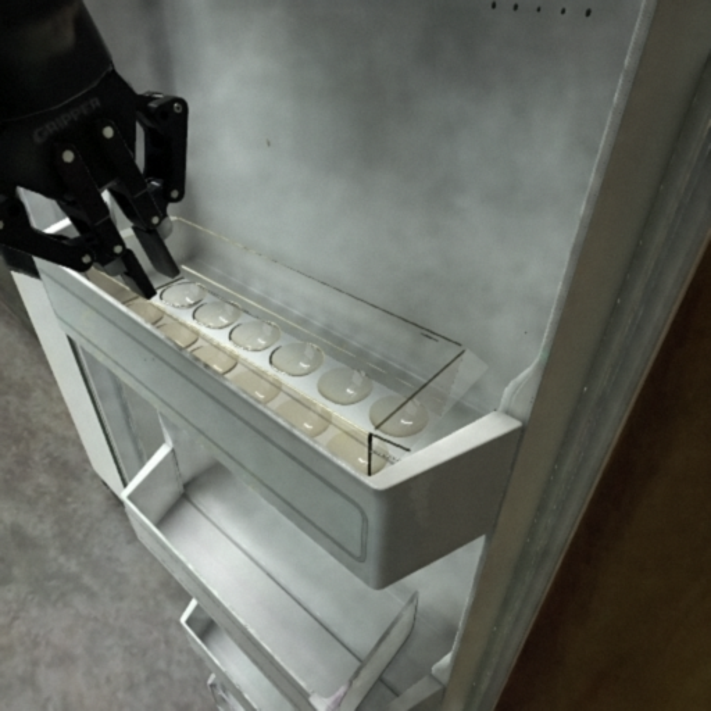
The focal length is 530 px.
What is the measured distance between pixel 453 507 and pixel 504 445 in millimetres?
45

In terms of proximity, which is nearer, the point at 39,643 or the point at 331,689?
the point at 331,689

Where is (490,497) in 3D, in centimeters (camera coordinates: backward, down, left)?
(-31.0, 8.3, -7.9)

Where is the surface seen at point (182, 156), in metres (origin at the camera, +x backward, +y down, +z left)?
(-0.315, -0.118, 0.102)

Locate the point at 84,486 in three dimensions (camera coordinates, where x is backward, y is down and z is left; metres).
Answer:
(-1.825, 0.450, 0.931)

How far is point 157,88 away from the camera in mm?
495

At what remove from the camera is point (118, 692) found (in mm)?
1332

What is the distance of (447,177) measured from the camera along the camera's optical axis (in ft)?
1.139

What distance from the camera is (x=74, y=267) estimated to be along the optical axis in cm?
28.8

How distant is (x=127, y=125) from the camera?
0.284m

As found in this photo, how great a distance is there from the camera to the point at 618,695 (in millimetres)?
694

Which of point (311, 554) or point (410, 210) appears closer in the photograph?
point (410, 210)

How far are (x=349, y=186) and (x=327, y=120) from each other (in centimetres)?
5.0

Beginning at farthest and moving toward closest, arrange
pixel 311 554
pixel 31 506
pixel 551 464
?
pixel 31 506 > pixel 311 554 > pixel 551 464

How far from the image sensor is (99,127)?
0.875 feet

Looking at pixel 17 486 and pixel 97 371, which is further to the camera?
pixel 17 486

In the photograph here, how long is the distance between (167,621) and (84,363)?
2.544 feet

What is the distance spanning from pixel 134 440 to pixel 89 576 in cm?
50.7

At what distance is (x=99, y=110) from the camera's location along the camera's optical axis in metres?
0.270

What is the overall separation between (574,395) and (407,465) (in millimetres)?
129

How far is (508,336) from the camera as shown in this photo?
37.1 cm

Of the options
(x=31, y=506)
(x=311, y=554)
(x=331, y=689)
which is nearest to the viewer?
(x=331, y=689)

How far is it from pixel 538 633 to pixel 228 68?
2.617 feet
